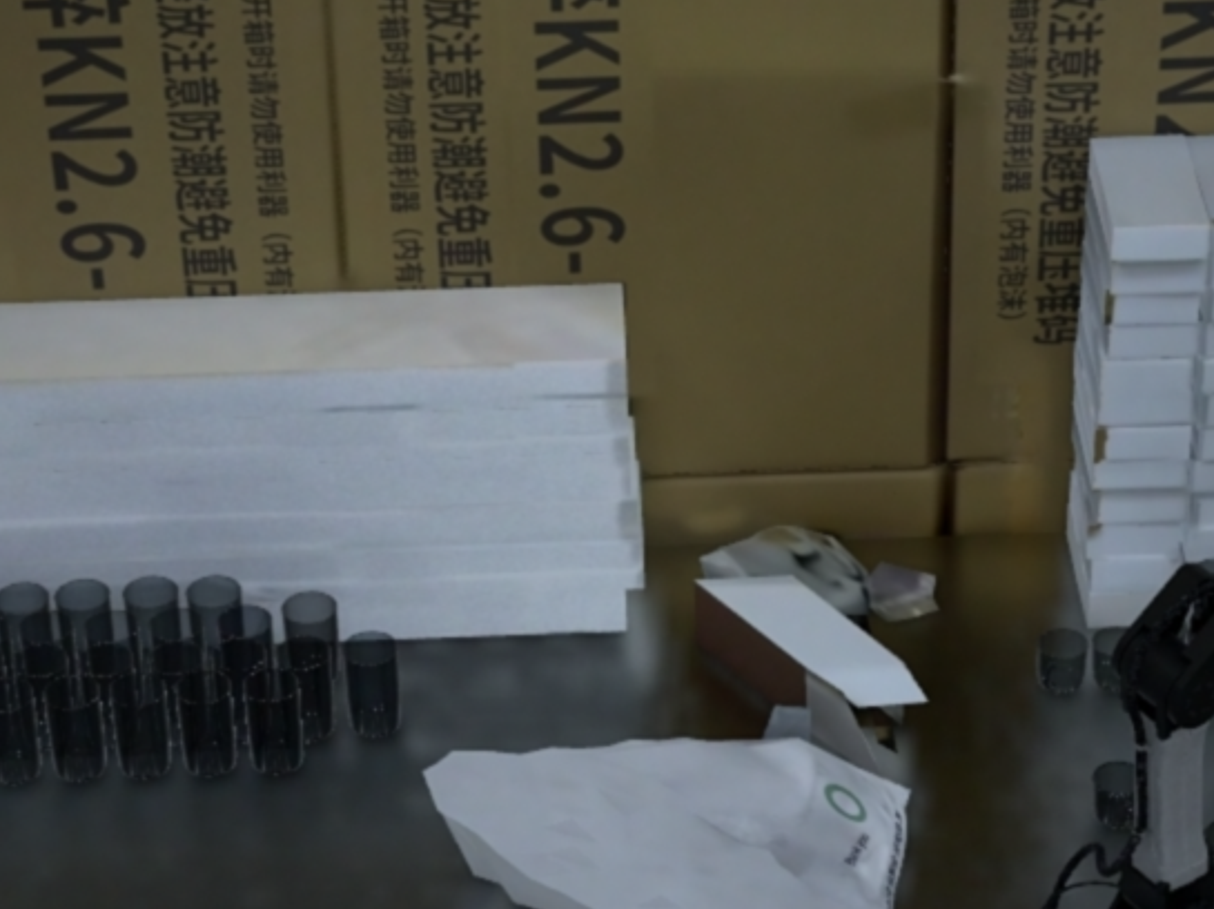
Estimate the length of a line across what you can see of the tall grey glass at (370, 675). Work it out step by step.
Real size ≈ 11.1 cm
Edges: (368, 630), (374, 737)
Apparent size = √((374 − 368)² + (737 − 630)²) = 107 px
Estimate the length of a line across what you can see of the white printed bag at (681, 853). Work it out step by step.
Real size ≈ 43.7 cm
Edges: (461, 853), (903, 853)
Apparent size = 903 − 461 = 442 px
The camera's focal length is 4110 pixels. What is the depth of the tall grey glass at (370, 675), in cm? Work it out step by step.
Distance = focal length × real size / apparent size = 4110 × 11.1 / 107 = 426.4 cm
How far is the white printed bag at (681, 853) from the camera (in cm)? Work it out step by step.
Distance = focal length × real size / apparent size = 4110 × 43.7 / 442 = 406.4 cm
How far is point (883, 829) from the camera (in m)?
4.072
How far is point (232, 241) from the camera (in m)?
4.310
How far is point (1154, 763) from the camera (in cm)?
375.2
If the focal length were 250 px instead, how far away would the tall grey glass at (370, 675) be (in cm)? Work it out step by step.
Distance = focal length × real size / apparent size = 250 × 11.1 / 107 = 25.9 cm
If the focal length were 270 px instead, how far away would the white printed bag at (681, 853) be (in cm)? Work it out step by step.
Distance = focal length × real size / apparent size = 270 × 43.7 / 442 = 26.7 cm
